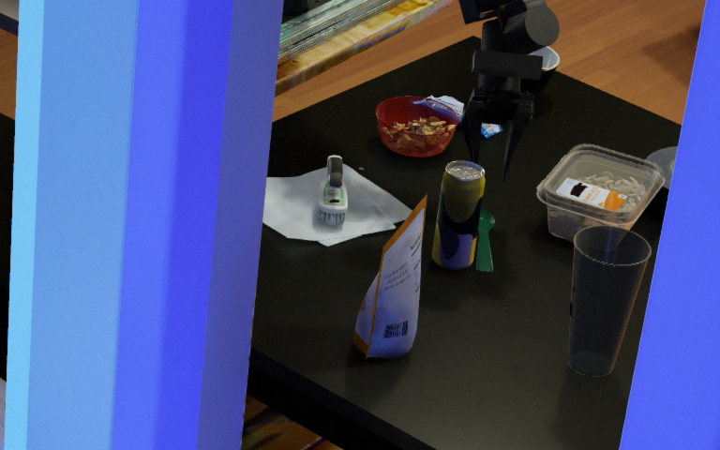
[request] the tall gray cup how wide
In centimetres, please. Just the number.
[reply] 8
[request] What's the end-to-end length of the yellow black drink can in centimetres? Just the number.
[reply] 15
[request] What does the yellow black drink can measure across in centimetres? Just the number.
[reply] 5
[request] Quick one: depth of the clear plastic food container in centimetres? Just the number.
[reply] 322
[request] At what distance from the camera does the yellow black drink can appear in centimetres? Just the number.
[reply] 303
